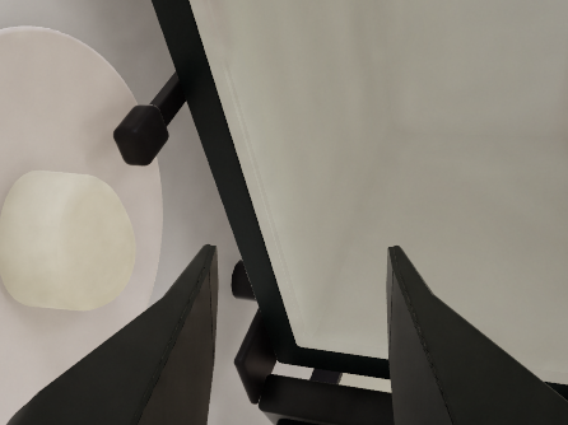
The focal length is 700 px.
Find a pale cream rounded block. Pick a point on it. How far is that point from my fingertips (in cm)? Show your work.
Where the fingertips would meet: at (303, 296), depth ≈ 17.2 cm
Pale cream rounded block: at (92, 261), depth ≈ 27.4 cm
Forward = object depth − fingertip depth = 27.4 − 17.2 = 10.2 cm
Right of the fingertips ≈ -8.4 cm
Down from the fingertips ≈ -0.8 cm
Straight-line distance = √(forward² + right² + down²) = √(10.2² + (-8.4)² + (-0.8)²) = 13.2 cm
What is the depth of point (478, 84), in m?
0.52
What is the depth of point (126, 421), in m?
0.10
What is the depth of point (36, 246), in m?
0.26
